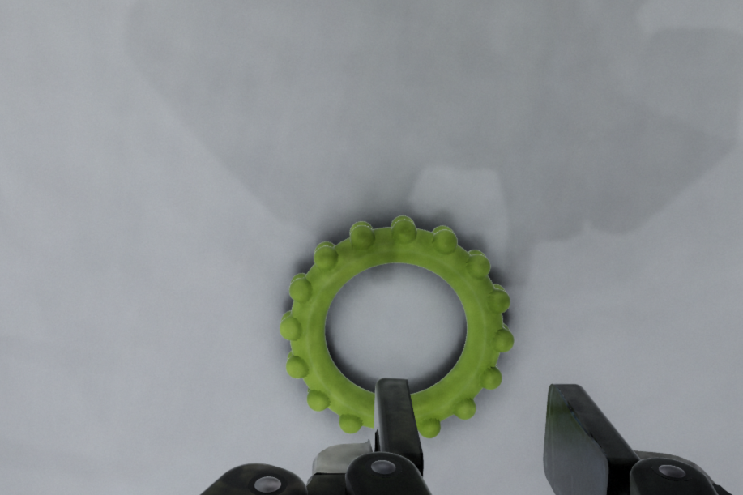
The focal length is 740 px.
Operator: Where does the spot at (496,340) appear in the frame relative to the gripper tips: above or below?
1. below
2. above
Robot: 2
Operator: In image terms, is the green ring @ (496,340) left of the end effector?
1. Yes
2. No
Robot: 2
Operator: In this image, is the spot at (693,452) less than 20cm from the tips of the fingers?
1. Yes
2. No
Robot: 1
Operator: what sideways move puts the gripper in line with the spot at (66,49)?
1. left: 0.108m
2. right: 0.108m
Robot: 1
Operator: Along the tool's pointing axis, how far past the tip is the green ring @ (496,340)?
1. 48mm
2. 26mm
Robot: 1
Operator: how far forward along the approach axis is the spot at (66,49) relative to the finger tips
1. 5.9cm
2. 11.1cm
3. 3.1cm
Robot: 1
